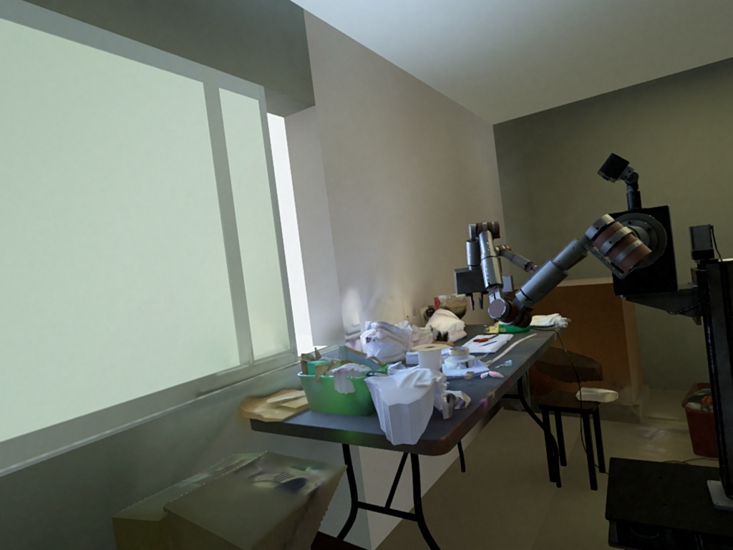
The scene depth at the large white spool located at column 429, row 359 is 1.46 m.
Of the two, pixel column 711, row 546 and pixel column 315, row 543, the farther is pixel column 711, row 546.
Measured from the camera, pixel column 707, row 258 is 1.47 m away.
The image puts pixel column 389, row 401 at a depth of 1.15 m.
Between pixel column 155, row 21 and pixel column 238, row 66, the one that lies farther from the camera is pixel column 238, row 66.
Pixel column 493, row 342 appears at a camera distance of 2.16 m.
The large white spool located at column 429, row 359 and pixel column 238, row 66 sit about 1.27 m from each other.
